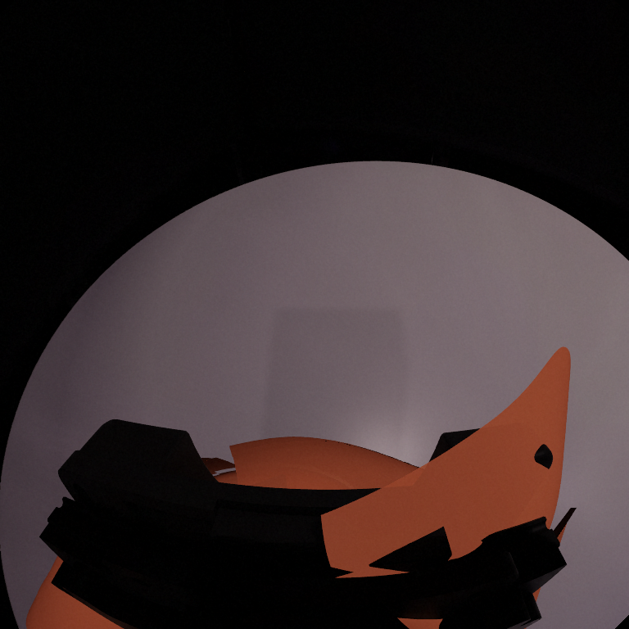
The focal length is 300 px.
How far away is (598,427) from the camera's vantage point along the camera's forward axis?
16.5 cm

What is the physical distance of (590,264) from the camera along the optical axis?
0.287m

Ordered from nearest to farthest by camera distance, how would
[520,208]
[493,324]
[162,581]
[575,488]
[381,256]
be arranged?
[162,581], [575,488], [493,324], [381,256], [520,208]

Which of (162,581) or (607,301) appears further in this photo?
(607,301)

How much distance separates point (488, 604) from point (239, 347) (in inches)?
8.90

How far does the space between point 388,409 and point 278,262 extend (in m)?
0.171

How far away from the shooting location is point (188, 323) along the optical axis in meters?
0.247

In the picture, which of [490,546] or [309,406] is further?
[309,406]

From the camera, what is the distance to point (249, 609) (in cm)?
2.1

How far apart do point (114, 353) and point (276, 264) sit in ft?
0.580

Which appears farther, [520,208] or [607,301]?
[520,208]

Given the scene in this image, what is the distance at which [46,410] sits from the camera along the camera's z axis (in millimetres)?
190

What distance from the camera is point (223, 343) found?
23.4cm

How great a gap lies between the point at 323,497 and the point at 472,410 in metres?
0.201

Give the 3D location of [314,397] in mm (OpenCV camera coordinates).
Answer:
(0, 58, 205)

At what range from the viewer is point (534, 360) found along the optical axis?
21.1 centimetres

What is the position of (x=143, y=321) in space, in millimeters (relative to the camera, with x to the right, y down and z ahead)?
(-160, 7, 250)

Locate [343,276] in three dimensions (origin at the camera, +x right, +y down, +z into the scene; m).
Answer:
(0.027, -0.035, 0.274)

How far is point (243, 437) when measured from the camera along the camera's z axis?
18.8 centimetres

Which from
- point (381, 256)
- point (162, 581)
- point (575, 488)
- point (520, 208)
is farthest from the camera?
point (520, 208)

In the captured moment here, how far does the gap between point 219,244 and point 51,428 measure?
0.257 meters

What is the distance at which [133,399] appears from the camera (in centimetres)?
20.3
